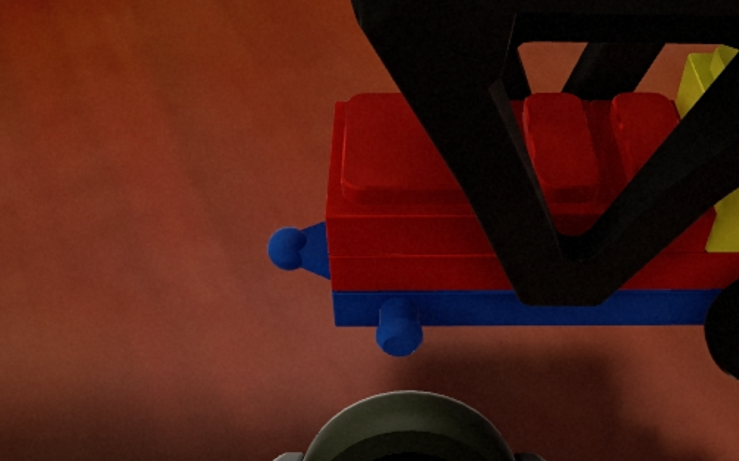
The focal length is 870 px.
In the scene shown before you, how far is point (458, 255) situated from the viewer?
0.146 m

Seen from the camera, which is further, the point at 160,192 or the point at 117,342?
the point at 160,192

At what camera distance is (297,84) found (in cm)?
37.2

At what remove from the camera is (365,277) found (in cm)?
15.0

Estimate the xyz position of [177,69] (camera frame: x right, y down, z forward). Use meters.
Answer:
(-0.083, -0.069, 0.382)

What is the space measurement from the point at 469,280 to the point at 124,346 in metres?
0.158

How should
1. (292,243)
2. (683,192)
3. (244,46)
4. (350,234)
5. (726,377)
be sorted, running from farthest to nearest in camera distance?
1. (244,46)
2. (726,377)
3. (292,243)
4. (350,234)
5. (683,192)

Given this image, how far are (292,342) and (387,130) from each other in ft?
0.449

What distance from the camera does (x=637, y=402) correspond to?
0.254 meters

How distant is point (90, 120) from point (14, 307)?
0.324ft

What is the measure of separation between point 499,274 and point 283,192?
0.184 metres

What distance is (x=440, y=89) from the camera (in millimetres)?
100

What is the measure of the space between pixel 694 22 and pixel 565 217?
0.046 metres

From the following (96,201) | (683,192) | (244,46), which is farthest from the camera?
(244,46)

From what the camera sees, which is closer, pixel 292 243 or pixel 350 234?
pixel 350 234

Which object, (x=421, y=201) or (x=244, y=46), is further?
(x=244, y=46)

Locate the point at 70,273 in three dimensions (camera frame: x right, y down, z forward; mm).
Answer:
(-100, 14, 297)

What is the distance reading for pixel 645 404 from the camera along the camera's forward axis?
25.3 centimetres

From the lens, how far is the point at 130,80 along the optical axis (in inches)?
14.84

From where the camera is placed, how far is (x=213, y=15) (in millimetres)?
413

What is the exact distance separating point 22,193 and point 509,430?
19.8 cm

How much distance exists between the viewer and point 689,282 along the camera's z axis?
149mm

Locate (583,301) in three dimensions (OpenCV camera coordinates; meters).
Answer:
(0.036, 0.012, 0.148)
